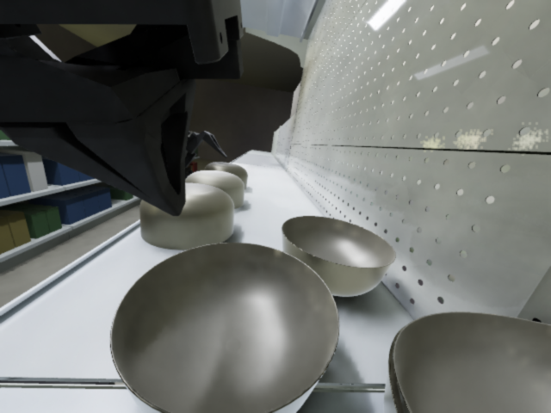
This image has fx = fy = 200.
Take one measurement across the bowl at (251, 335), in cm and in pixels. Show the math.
Actual size ≈ 12.2 cm
Opposite edges: (111, 327), (338, 327)
Apparent size = 338 − 111 = 227 px
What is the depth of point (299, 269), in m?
0.167
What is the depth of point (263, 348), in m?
0.137
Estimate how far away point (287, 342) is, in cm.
13.8
